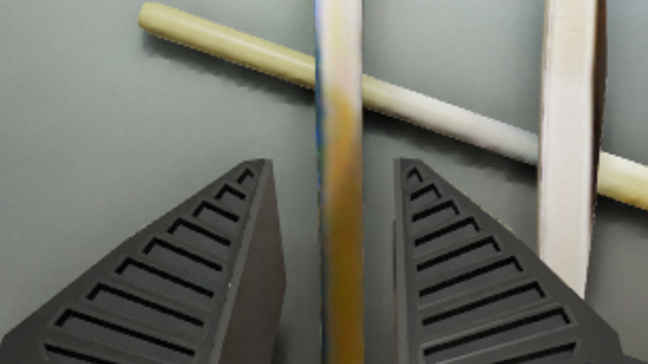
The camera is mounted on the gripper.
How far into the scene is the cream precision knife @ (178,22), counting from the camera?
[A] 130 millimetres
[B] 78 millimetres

[A] 130 millimetres

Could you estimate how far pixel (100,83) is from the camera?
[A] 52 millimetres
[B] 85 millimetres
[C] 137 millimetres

[C] 137 millimetres

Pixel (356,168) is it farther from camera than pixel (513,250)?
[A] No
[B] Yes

[B] Yes

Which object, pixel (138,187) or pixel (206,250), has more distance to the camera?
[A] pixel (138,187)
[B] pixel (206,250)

[A] pixel (138,187)

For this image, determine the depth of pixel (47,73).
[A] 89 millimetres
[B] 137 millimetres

[B] 137 millimetres

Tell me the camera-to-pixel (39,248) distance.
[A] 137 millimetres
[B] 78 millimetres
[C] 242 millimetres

[A] 137 millimetres

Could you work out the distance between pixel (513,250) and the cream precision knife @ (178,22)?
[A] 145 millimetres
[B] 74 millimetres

[B] 74 millimetres

